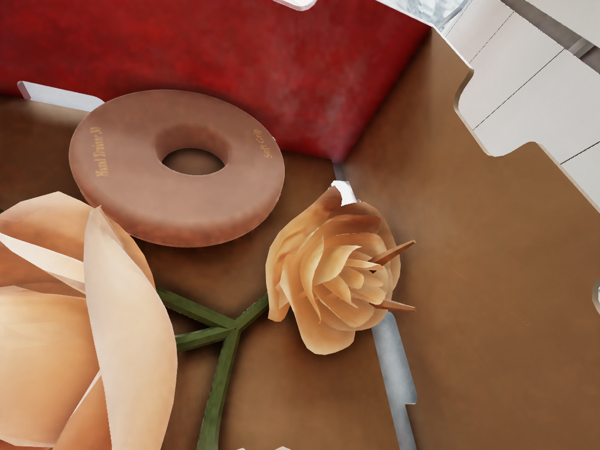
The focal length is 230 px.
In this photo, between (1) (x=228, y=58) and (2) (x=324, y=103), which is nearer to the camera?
(1) (x=228, y=58)

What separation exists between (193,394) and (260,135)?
0.12 m

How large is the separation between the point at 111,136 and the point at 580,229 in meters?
0.16

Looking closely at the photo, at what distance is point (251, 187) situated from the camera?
103 millimetres

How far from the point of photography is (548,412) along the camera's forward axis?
0.06 metres

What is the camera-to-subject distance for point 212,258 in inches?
4.40

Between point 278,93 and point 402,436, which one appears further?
point 278,93

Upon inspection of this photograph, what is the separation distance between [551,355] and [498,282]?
0.02 metres

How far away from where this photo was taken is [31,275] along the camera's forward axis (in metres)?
0.06

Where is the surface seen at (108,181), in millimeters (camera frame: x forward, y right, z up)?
(83, -69, 16)

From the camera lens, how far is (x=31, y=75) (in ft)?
0.37

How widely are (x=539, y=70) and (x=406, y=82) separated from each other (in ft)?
2.94

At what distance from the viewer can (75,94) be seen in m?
0.14

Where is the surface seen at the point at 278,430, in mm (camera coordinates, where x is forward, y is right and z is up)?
(87, -8, -78)

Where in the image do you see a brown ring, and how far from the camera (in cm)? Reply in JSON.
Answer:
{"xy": [241, 190], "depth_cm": 10.1}

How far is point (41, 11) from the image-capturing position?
9.4cm

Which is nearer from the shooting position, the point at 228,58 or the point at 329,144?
the point at 228,58

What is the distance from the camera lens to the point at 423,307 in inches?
4.11
